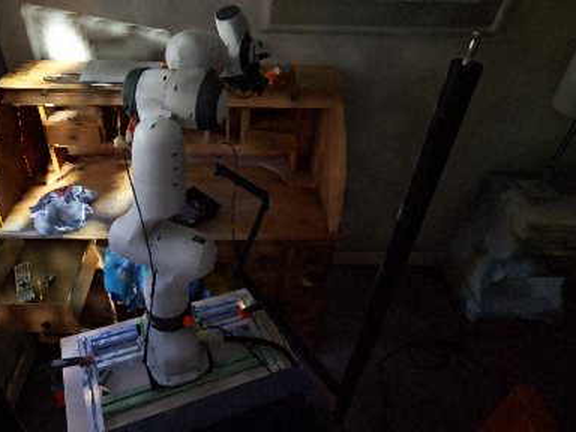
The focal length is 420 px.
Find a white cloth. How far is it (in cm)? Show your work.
Location: (54, 216)
Edge pixels: (30, 216), (89, 206)
Span in the image = √((89 − 30)² + (216 − 206)²) = 60 px
Real span ≈ 20.8 cm
Depth = focal length × real span ÷ span in the image = 420 × 20.8 ÷ 60 = 145.6 cm
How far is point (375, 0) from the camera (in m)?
1.587
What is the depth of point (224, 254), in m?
1.595
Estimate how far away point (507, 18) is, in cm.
164.4
